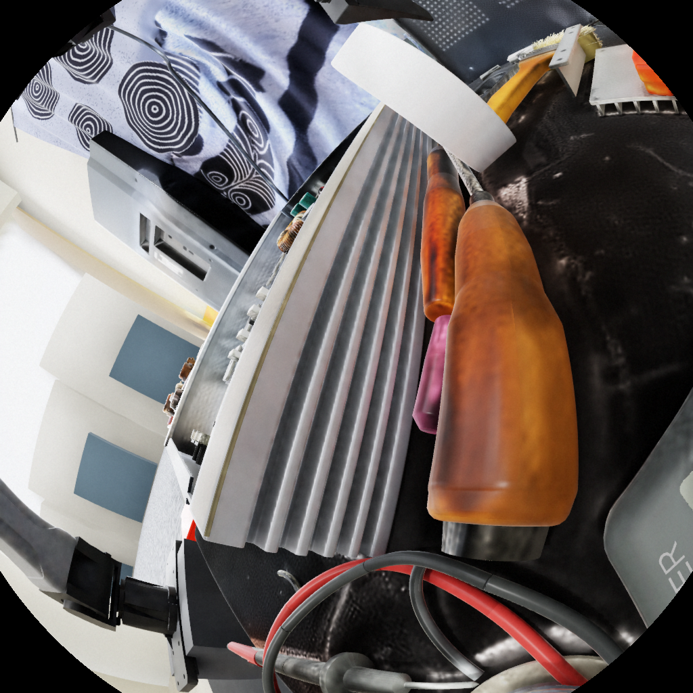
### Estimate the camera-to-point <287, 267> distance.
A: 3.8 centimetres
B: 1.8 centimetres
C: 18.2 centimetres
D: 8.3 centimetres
D: 8.3 centimetres

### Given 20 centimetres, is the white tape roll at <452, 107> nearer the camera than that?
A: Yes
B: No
A: Yes

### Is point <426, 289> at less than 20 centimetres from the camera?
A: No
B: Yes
B: Yes

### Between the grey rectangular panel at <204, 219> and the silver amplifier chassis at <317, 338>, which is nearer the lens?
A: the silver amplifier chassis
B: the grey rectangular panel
A: the silver amplifier chassis

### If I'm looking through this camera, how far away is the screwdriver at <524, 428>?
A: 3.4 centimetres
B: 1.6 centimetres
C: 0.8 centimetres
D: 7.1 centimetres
A: 3.4 centimetres

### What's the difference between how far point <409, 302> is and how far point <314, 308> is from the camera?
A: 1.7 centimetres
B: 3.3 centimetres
B: 3.3 centimetres

